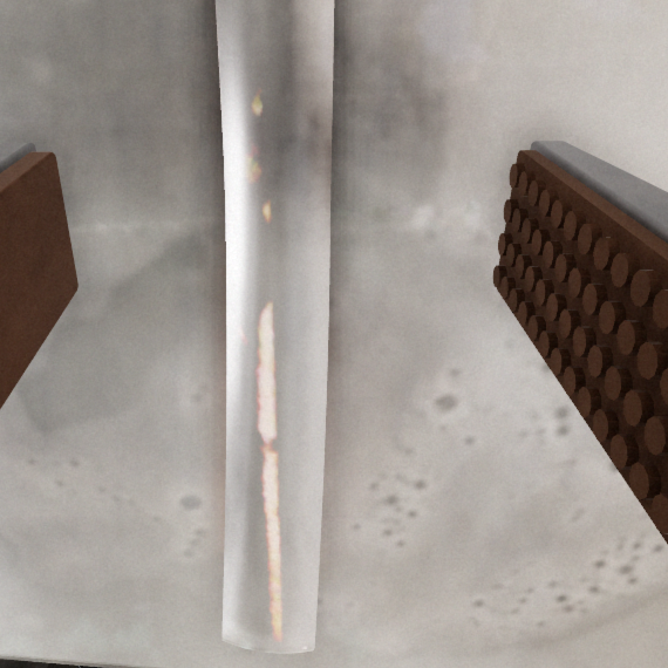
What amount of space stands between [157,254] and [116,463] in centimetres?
5.0

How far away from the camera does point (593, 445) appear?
0.481ft

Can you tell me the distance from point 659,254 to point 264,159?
0.187 feet

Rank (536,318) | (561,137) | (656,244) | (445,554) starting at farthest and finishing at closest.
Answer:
(445,554) > (561,137) > (536,318) > (656,244)

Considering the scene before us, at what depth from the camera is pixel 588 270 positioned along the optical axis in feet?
0.23

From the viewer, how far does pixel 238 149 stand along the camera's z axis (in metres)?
0.10

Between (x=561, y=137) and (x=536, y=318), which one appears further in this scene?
(x=561, y=137)

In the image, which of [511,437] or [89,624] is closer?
[511,437]

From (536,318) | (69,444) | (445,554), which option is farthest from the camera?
(445,554)

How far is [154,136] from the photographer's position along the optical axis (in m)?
0.11

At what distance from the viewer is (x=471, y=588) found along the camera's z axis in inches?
6.56

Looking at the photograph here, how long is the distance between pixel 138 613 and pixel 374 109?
0.13 metres

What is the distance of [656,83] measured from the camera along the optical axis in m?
0.11

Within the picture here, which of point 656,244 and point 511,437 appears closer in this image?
point 656,244

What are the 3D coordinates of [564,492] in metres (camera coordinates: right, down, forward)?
(0.052, 0.036, 0.153)

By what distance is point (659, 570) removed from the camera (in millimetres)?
168

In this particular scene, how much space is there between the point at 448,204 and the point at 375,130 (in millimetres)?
18

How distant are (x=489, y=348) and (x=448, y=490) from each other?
3.7cm

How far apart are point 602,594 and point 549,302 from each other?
0.12m

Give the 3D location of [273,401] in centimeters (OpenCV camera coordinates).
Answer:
(-1.1, 1.2, 11.4)

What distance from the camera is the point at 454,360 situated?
13.3cm

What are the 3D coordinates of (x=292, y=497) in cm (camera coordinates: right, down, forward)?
(-0.8, 3.1, 12.4)

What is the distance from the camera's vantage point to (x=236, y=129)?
3.75 inches
